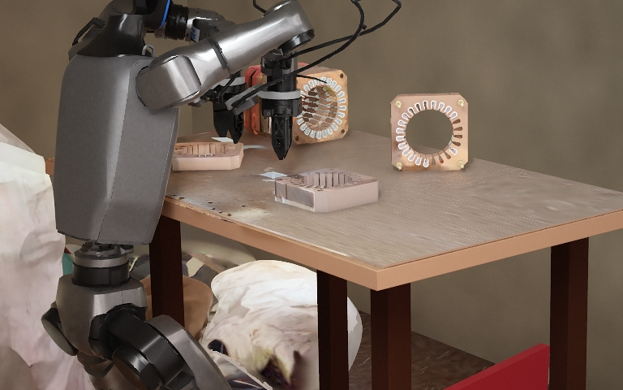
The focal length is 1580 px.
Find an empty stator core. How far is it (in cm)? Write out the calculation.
Position in the image: (326, 198)
Opposite edges: (275, 190), (377, 190)
Size in pixels = 377 - 275 = 102 px
Actual size ≈ 16.2 cm
Distance = focal length · actual size / size in pixels = 1580 · 16.2 / 102 = 250.9 cm
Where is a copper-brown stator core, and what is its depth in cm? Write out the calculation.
Position in the image: (407, 157)
Opposite edges: (428, 93), (430, 170)
Size in pixels = √((430 - 428)² + (170 - 93)²) = 77 px
Actual size ≈ 13.2 cm
Distance = focal length · actual size / size in pixels = 1580 · 13.2 / 77 = 270.9 cm
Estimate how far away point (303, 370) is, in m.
3.89
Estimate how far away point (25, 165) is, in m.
3.74
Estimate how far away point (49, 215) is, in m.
3.75
